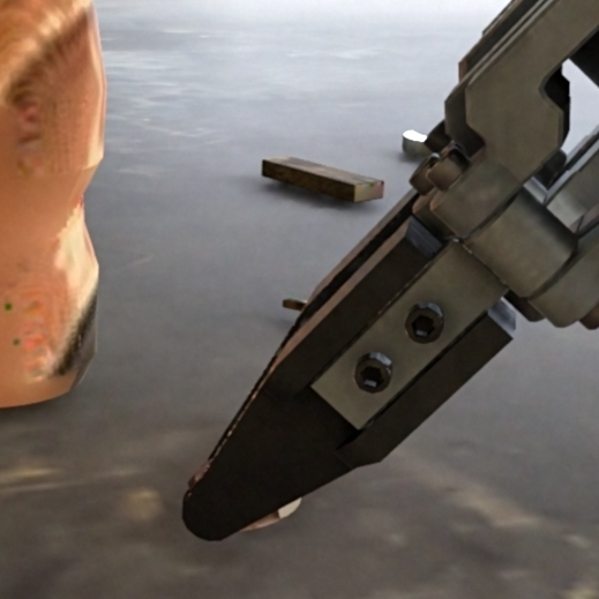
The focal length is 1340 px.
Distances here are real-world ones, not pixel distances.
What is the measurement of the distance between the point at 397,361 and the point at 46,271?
0.135 meters

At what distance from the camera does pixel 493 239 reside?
6.48 inches

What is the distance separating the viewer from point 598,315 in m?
0.168

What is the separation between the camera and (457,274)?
0.179 m

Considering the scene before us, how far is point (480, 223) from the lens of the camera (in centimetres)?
16.4

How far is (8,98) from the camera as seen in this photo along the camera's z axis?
0.916 ft

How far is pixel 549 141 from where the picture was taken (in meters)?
0.159

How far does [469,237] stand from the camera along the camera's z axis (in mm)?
167

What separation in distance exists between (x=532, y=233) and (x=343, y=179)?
0.349 meters

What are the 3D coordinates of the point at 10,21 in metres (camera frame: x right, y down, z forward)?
(-0.059, -0.057, 0.277)

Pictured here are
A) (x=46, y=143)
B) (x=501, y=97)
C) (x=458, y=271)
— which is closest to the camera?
(x=501, y=97)

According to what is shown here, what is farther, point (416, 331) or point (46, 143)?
point (46, 143)

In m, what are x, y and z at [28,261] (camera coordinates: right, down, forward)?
(-0.060, -0.008, 0.295)

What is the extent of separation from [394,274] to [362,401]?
19 mm

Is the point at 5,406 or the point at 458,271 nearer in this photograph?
the point at 458,271

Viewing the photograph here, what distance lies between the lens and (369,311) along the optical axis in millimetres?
182

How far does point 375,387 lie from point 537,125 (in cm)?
4.3

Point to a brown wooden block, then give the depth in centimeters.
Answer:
(351, 187), 50.4 centimeters
